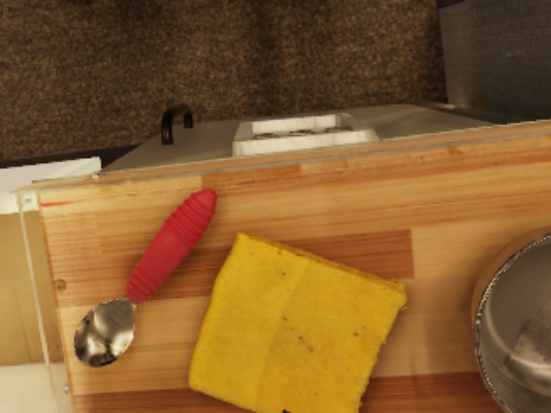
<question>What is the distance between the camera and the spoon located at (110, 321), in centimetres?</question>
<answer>38</answer>
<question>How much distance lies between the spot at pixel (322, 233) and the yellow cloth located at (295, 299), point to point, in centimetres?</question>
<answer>4</answer>
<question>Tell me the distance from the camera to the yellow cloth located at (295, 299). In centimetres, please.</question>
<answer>36</answer>
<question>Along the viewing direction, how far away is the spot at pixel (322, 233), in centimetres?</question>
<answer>37</answer>
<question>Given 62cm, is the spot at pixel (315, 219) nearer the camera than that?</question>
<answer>Yep</answer>
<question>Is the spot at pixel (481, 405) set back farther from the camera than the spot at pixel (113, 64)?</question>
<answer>Nope</answer>
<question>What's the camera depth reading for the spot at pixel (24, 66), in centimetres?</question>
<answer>85</answer>
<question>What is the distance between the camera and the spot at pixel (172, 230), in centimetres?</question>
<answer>35</answer>
